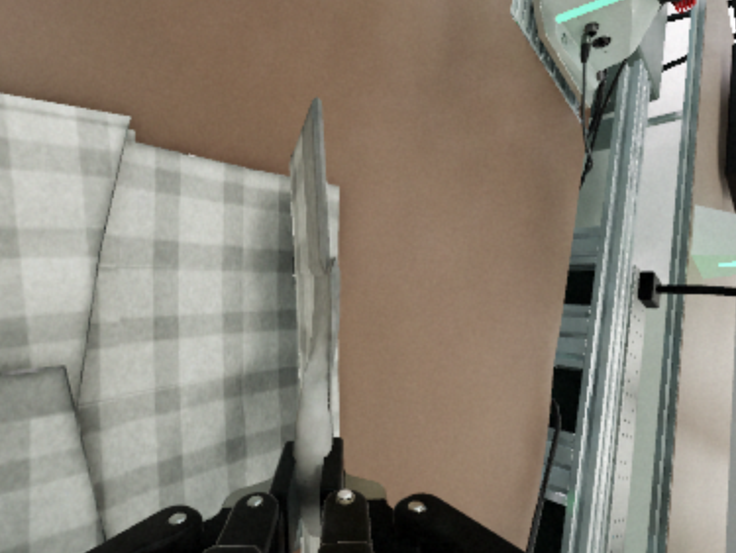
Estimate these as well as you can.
[request] From the camera, how far is pixel (142, 112)?
[reply] 22.9 cm.
[request] Taking 11 cm as the threshold, is pixel (191, 210) beyond it from the camera?
[reply] Yes.
[request] How far is pixel (289, 206) from me, looking through this camera?
[reply] 28.5 cm.
[request] Roughly how far is pixel (279, 465) from pixel (191, 210) in the actual scene?
[reply] 16.5 cm.
